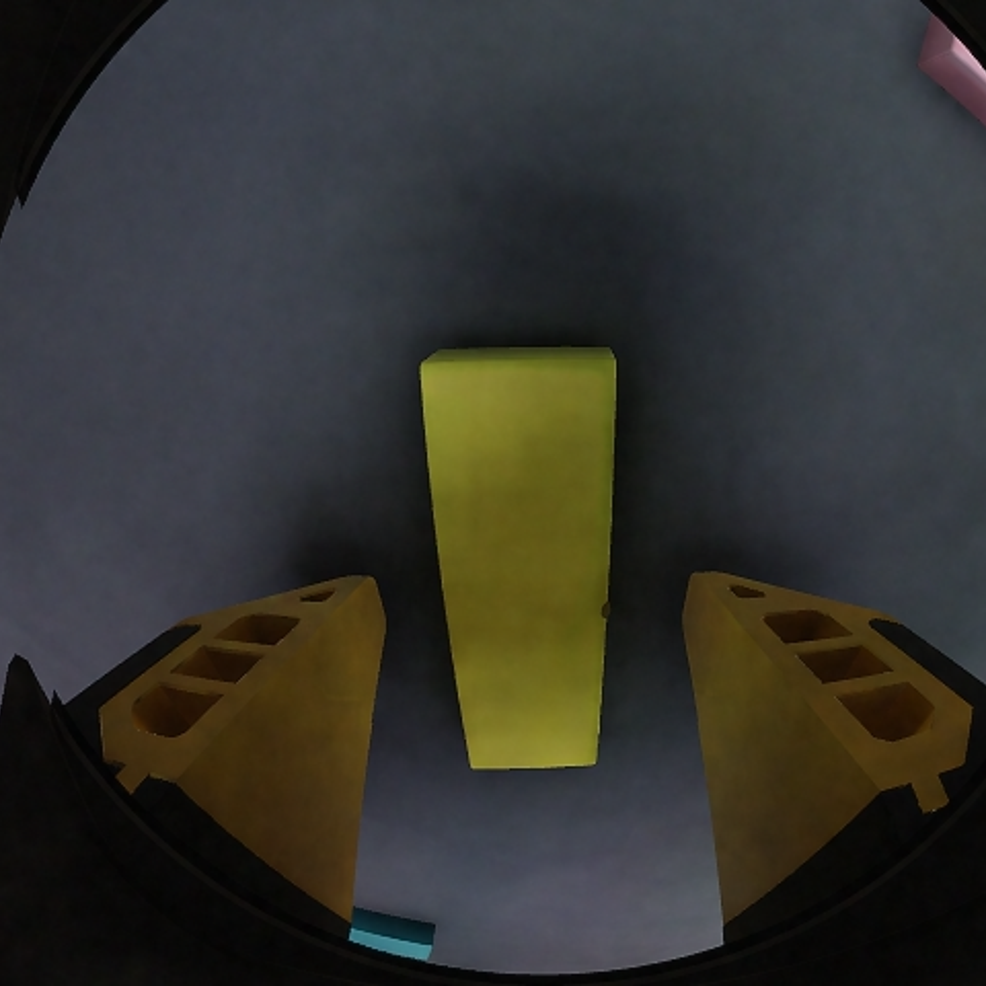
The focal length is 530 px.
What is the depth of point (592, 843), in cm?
15.1
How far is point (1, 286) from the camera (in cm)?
7.5
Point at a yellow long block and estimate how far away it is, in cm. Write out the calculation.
Position in the image: (514, 496)
Edge pixels: (437, 557), (609, 557)
Size in the image = 609 − 437 = 172 px
Physical size ≈ 3.0 cm
Depth = focal length × physical size / size in the image = 530 × 3.0 / 172 = 9.2 cm
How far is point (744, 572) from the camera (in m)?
0.107
